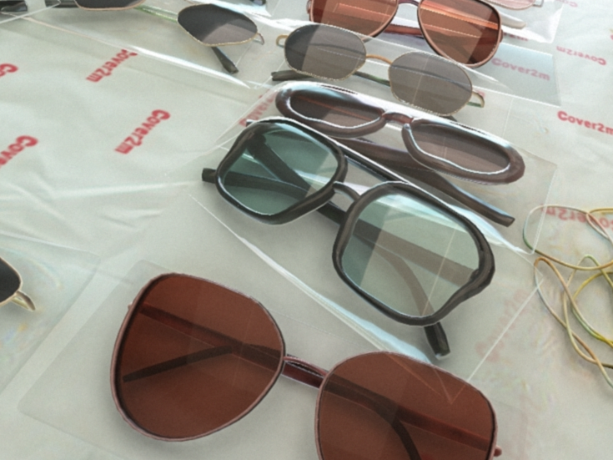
### Please report the distance between the lens and the yellow rubber bands at pixel (583, 321).
(1) 413 mm
(2) 202 mm
(2)

### How far off is the point at (319, 419) from whoever took this picture?
(1) 151 mm
(2) 317 mm
(3) 72 mm
(4) 665 mm
(1)

### What depth does the camera see the reddish-brown sunglasses at pixel (422, 438) at?
(1) 94 mm
(2) 145 mm
(2)

### How far is the point at (466, 225) from me, looking through this camera?
(1) 631 mm
(2) 342 mm
(3) 185 mm
(3)

### need distance the yellow rubber bands at pixel (583, 321) to the reddish-brown sunglasses at pixel (422, 438)
(1) 110 mm
(2) 77 mm
(3) 156 mm
(4) 54 mm
(1)

